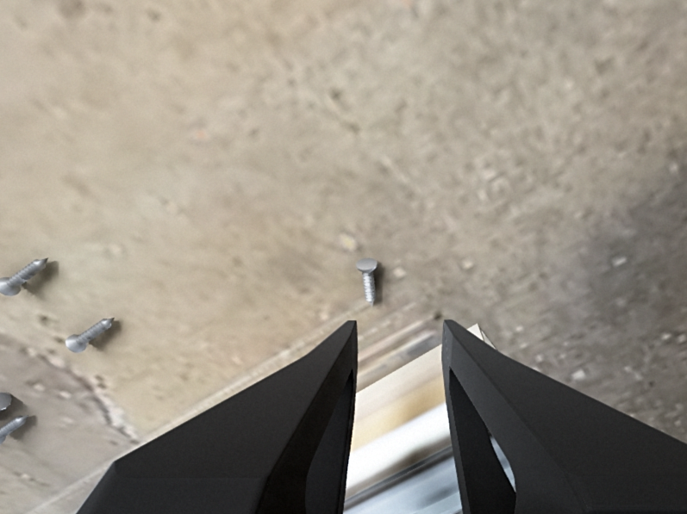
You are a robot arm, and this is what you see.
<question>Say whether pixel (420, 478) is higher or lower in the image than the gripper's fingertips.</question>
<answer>lower</answer>
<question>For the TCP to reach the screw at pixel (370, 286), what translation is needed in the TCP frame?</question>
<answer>10 mm to the left, 2 mm up and 28 mm forward</answer>
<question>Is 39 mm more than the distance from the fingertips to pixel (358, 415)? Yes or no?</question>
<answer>no</answer>
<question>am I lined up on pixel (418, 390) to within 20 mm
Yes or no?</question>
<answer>no</answer>
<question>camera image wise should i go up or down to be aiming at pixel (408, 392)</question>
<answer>down</answer>
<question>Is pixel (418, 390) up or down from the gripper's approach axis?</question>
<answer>down</answer>
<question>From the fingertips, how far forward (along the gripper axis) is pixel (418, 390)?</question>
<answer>15 mm</answer>
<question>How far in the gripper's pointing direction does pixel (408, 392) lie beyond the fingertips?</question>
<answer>17 mm</answer>
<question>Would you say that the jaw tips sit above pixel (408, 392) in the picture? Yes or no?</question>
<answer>yes</answer>
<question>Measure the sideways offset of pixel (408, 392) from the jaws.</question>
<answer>4 mm to the right</answer>
